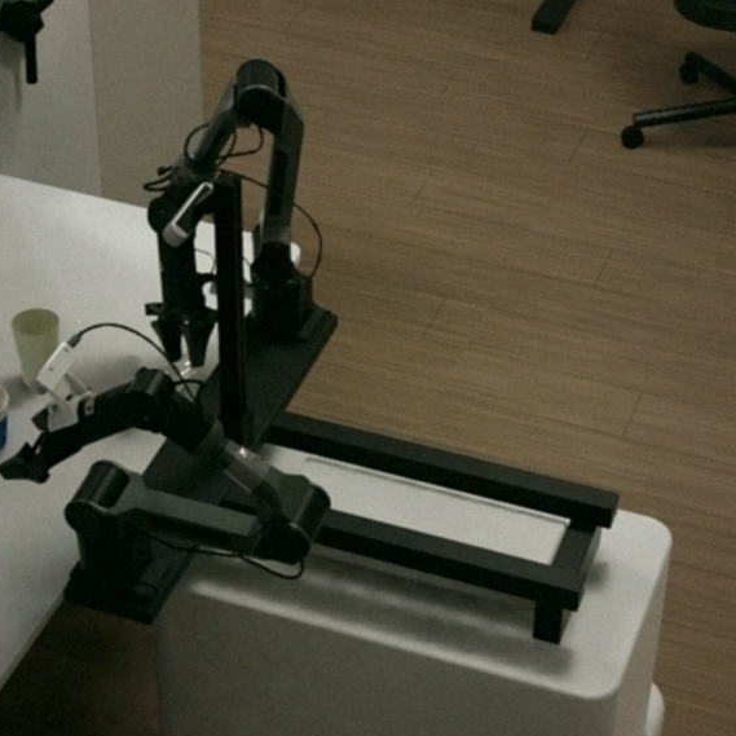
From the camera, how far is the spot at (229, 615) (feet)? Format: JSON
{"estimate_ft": 9.9}
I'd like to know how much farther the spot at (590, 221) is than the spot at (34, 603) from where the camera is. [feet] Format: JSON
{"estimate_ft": 6.8}
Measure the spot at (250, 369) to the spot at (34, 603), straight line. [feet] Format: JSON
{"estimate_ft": 1.8}
